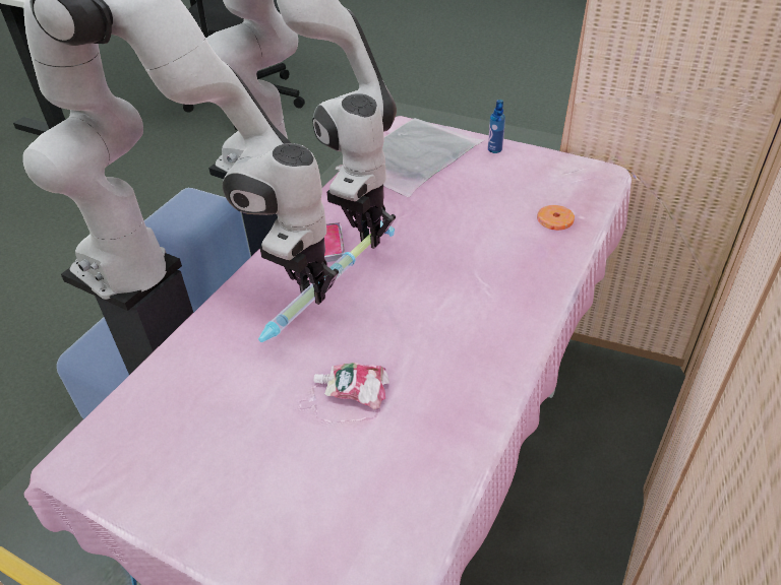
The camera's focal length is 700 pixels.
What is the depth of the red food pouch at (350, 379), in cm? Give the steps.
Real span ≈ 11.2 cm
Edge pixels: (330, 373), (384, 389)
Apparent span = √((384 - 330)² + (389 - 373)²) = 56 px
Distance from the camera = focal length · real span / apparent span = 700 · 11.2 / 56 = 140.0 cm
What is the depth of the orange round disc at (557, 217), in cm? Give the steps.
Real span ≈ 9.0 cm
Edge pixels: (536, 217), (574, 217)
Apparent span = 574 - 536 = 38 px
Distance from the camera = focal length · real span / apparent span = 700 · 9.0 / 38 = 165.8 cm
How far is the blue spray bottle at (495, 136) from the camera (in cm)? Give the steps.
Real span ≈ 12.0 cm
Edge pixels: (494, 153), (498, 110)
Apparent span = √((498 - 494)² + (153 - 110)²) = 43 px
Distance from the camera = focal length · real span / apparent span = 700 · 12.0 / 43 = 195.3 cm
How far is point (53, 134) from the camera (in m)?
1.265
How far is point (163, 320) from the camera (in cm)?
159.9
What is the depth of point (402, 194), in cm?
178.9
